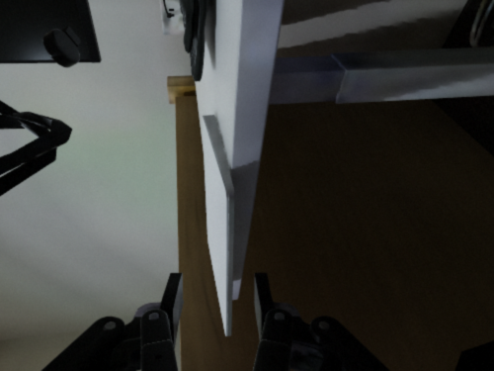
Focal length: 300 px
In this image, point (x=292, y=293) sits on the gripper's right.
The gripper's remaining advance to be level with point (x=220, y=144) is 4.7 centimetres.
In the pointing direction, the distance still to close between the jaws and point (x=256, y=203) is 38.8 centimetres.
The lateral shift required before the jaws line up with point (x=256, y=203) is 6.8 centimetres right.
To face point (x=220, y=144) head-on, the hand should translate 0.1 centimetres right and 8.2 centimetres up.
